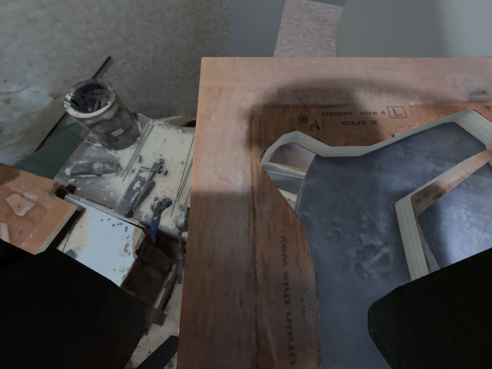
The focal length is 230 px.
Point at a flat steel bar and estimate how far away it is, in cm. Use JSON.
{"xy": [132, 193], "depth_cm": 55.7}
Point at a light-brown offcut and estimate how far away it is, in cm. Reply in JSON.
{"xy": [22, 204], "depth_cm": 43.9}
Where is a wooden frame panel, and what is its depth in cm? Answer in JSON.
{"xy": [243, 236], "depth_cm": 10.3}
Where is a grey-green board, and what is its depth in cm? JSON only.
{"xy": [74, 130], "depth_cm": 88.1}
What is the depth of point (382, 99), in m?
0.13
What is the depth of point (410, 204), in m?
0.11
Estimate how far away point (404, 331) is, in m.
0.07
